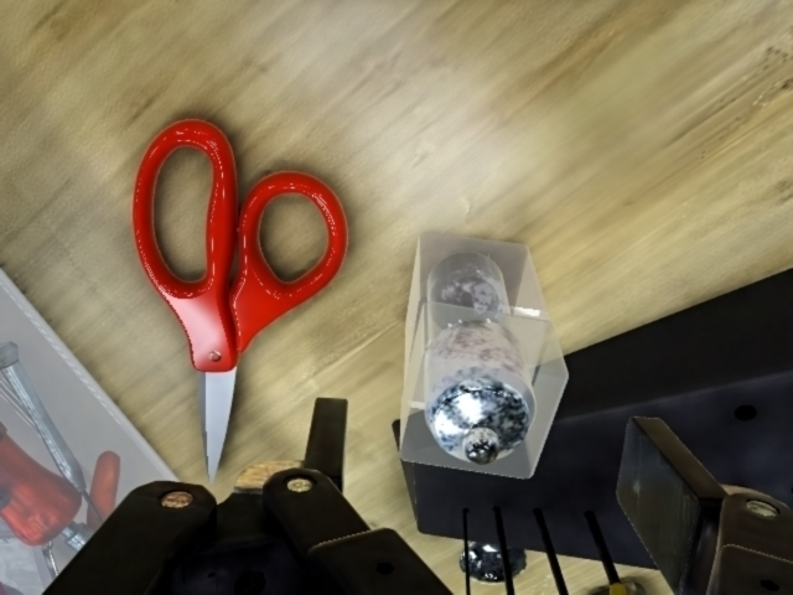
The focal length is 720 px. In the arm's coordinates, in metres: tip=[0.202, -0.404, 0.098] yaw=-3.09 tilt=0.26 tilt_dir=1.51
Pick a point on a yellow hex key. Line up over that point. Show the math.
Yellow hex key: at (613, 590)
Where the gripper would land: (475, 385)
Gap right in the picture ≈ 0.060 m
Gap up in the picture ≈ -0.089 m
Picture right, in the arm's axes = (cos(yaw), sin(yaw)) = (cos(-3.09), sin(-3.09)) = (-0.999, -0.052)
Picture up, in the arm's axes = (-sin(yaw), cos(yaw)) = (0.052, -0.999)
Move = gap right × picture right + gap up × picture up = 0.060 × (-0.999, -0.052) + (-0.089) × (0.052, -0.999) = (-0.065, 0.086) m
Goal = tip + move = (0.202, -0.404) + (-0.065, 0.086) = (0.137, -0.318) m
Distance to move = √((-0.065)² + 0.086²) = 0.108 m
Already lined up (within 0.02 m)? 0.108 ≥ 0.02, so no
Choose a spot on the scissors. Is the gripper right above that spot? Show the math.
Scissors: at (259, 295)
Where the gripper would land: (475, 385)
Gap right in the picture ≈ -0.071 m
Gap up in the picture ≈ -0.019 m, ignoring height (the point only appears above the landing spot because of the viewpoint)
Picture right, in the arm's axes = (cos(yaw), sin(yaw)) = (cos(-3.09), sin(-3.09)) = (-0.999, -0.052)
Picture up, in the arm's axes = (-sin(yaw), cos(yaw)) = (0.052, -0.999)
Move = gap right × picture right + gap up × picture up = -0.071 × (-0.999, -0.052) + (-0.019) × (0.052, -0.999) = (0.070, 0.023) m
Goal = tip + move = (0.202, -0.404) + (0.070, 0.023) = (0.272, -0.381) m
Distance to move = √(0.070² + 0.023²) = 0.074 m
Lined up (within 0.02 m)? 0.074 ≥ 0.02, so no
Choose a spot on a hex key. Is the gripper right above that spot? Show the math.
Hex key: at (550, 557)
Where the gripper would land: (475, 385)
Gap right in the picture ≈ 0.042 m
Gap up in the picture ≈ -0.095 m
Picture right, in the arm's axes = (cos(yaw), sin(yaw)) = (cos(-3.09), sin(-3.09)) = (-0.999, -0.052)
Picture up, in the arm's axes = (-sin(yaw), cos(yaw)) = (0.052, -0.999)
Move = gap right × picture right + gap up × picture up = 0.042 × (-0.999, -0.052) + (-0.095) × (0.052, -0.999) = (-0.047, 0.093) m
Goal = tip + move = (0.202, -0.404) + (-0.047, 0.093) = (0.155, -0.311) m
Distance to move = √((-0.047)² + 0.093²) = 0.104 m
Lined up (within 0.02 m)? 0.104 ≥ 0.02, so no
